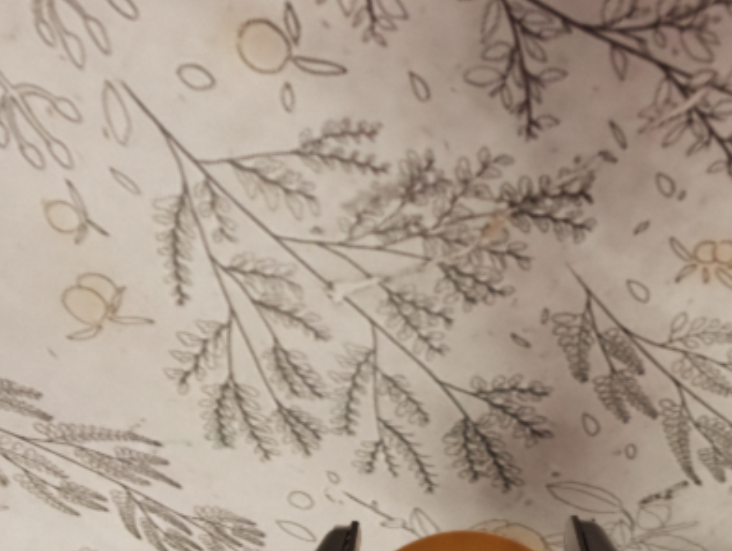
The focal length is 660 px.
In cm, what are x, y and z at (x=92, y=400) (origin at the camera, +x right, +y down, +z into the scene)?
(-6.1, 2.8, 16.5)

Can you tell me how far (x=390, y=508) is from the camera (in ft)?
0.563

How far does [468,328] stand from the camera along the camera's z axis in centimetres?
14.1

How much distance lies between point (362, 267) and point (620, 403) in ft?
0.221

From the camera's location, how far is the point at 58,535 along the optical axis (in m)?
0.190

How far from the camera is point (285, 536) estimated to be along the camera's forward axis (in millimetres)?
181

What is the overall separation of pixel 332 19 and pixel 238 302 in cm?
6.2

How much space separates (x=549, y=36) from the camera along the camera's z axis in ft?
0.359

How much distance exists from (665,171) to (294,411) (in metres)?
0.098

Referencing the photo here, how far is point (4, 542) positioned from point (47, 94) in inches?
5.01

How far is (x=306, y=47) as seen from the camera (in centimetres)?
11.7

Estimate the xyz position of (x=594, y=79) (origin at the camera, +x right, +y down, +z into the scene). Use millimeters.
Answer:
(41, -35, 112)

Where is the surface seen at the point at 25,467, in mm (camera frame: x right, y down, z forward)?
(-81, 46, 179)

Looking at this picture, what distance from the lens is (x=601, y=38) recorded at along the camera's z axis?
108mm

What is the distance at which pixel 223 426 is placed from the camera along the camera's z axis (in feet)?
0.539

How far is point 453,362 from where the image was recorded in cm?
14.6

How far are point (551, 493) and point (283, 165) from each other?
4.06 inches

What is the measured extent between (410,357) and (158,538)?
90 mm
